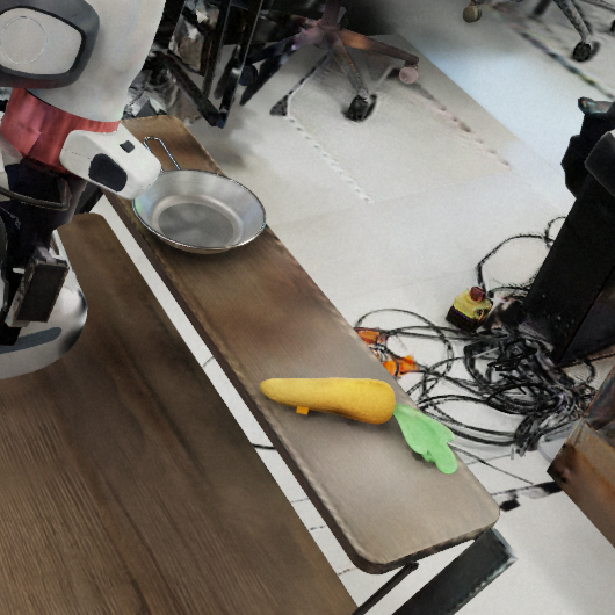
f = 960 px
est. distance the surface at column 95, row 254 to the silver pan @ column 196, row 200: 0.173 m
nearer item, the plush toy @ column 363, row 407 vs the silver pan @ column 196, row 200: the plush toy
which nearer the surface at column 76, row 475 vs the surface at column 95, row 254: the surface at column 76, row 475
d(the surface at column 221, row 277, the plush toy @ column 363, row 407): 0.217 m
